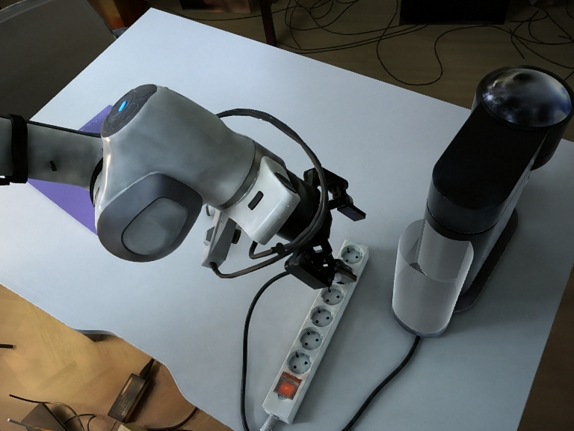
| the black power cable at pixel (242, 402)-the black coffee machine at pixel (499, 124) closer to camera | The black coffee machine. |
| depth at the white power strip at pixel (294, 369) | 82.6cm. |
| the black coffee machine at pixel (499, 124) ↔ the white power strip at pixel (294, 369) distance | 48.5cm. |
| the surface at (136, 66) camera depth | 131.5cm. |
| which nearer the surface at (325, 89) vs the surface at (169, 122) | The surface at (169, 122). |
